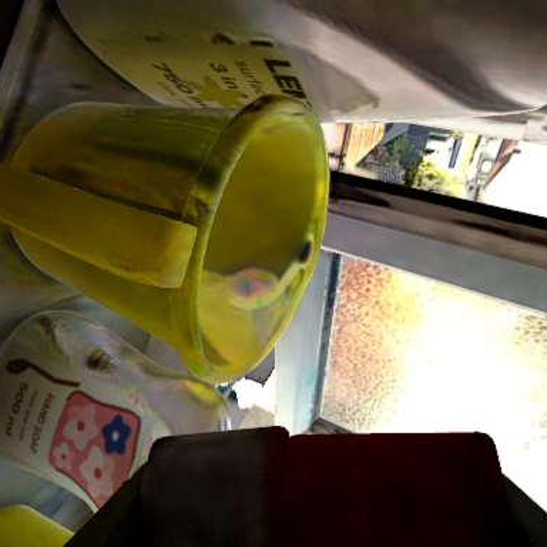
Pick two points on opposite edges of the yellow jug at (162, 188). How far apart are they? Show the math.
Actual size ≈ 10.8 cm
Edge pixels: (87, 297), (218, 108)
Size in pixels = √((218 - 87)² + (297 - 108)²) = 230 px
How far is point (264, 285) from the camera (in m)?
0.257
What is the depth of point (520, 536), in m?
0.065
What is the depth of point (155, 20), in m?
0.156
